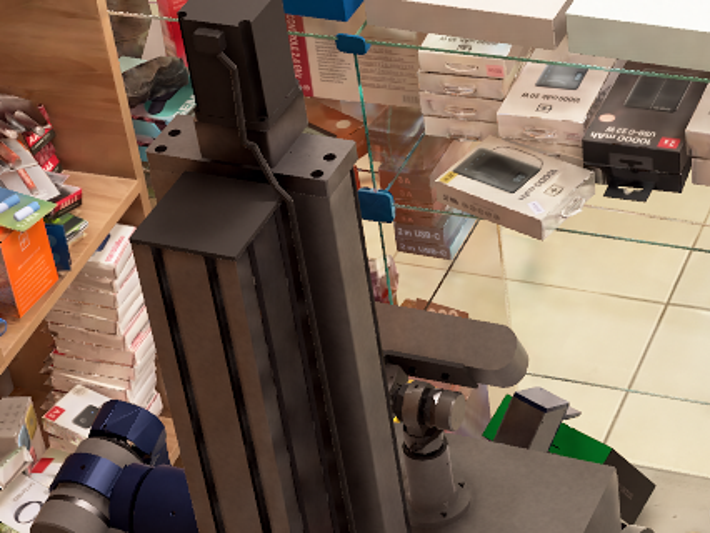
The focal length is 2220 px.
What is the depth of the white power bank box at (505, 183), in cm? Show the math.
True size ≈ 14.5 cm
Endpoints: (453, 165), (581, 211)
Apparent size = √((581 - 453)² + (211 - 165)²) = 136 px
Depth = focal length · true size / apparent size = 2220 · 14.5 / 136 = 236.7 cm
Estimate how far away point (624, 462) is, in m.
2.71
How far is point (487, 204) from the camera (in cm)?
228.4
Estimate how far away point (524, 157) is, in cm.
233.3
